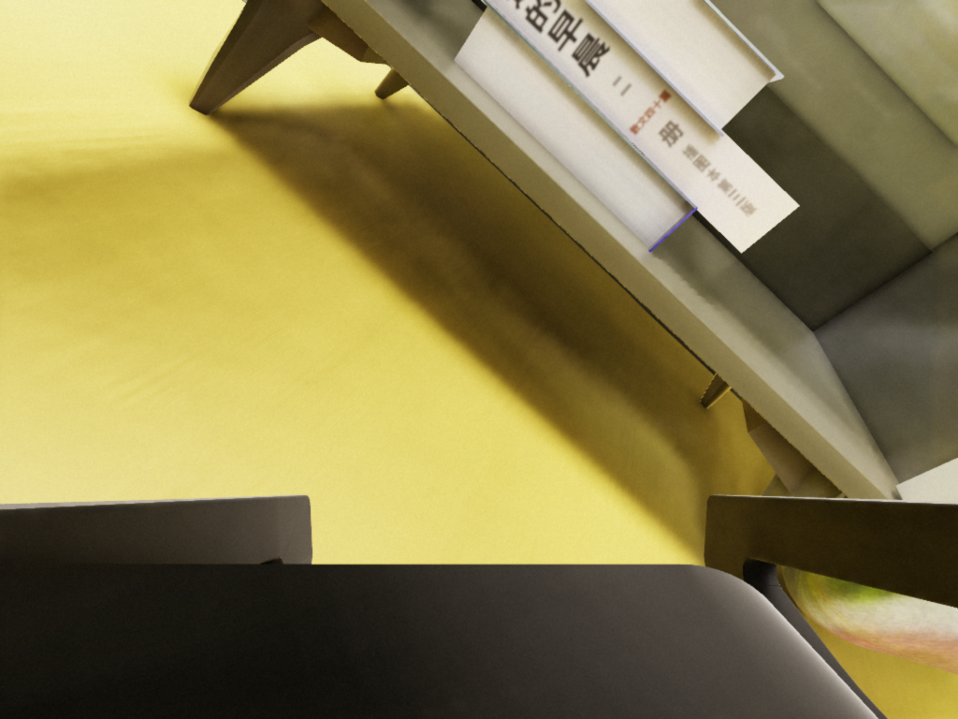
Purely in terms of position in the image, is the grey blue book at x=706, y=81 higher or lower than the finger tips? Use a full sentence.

The grey blue book at x=706, y=81 is higher in the image.

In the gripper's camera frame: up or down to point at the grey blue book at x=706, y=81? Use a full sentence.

To point right at the grey blue book at x=706, y=81, the image-frame shift for the gripper is up.

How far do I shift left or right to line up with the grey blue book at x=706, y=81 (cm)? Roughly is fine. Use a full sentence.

The left-right offset of the grey blue book at x=706, y=81 with respect to the end effector is 11 centimeters to the right.

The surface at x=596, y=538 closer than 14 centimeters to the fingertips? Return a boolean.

False

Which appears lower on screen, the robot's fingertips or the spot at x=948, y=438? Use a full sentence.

The robot's fingertips are lower in the shot.

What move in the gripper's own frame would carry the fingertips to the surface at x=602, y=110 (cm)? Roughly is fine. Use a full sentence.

My fingers reach the surface at x=602, y=110 once I move 6 centimeters to the right, 14 centimeters up and 21 centimeters forward.

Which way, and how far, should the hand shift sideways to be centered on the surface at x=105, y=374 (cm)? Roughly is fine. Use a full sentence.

The lateral shift required before the jaws line up with the surface at x=105, y=374 is 15 centimeters to the left.

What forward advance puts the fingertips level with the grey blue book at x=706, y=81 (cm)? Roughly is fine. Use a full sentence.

For the fingertips to be even with the grey blue book at x=706, y=81, the arm must advance 18 centimeters.

